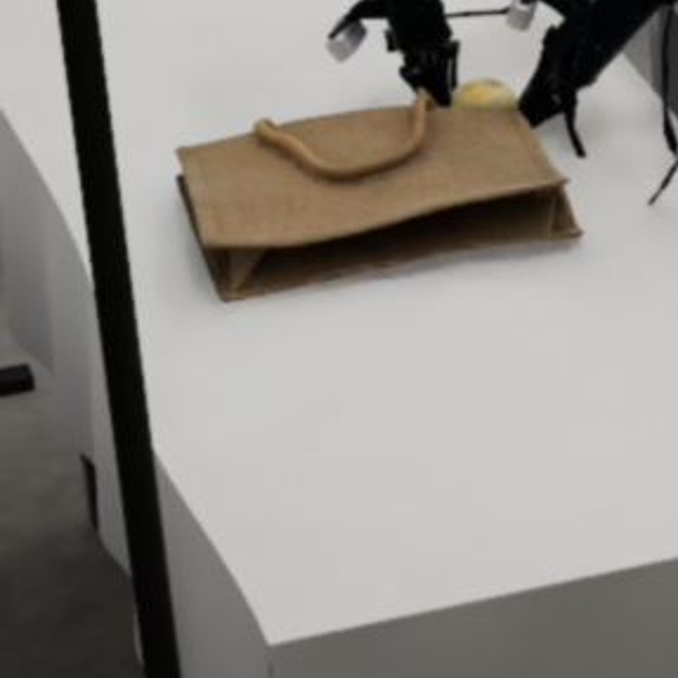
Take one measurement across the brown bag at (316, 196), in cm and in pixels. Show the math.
Real size ≈ 36.5 cm
Edges: (189, 220), (545, 154)
Apparent size = sqrt((545 - 189)^2 + (220 - 154)^2) = 362 px
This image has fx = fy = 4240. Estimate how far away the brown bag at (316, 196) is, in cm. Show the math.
Depth = focal length * real size / apparent size = 4240 * 36.5 / 362 = 427.5 cm
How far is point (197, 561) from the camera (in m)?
3.72
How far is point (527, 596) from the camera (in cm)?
354.7
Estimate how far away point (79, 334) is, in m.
4.27
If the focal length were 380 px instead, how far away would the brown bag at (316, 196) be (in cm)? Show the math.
Depth = focal length * real size / apparent size = 380 * 36.5 / 362 = 38.3 cm
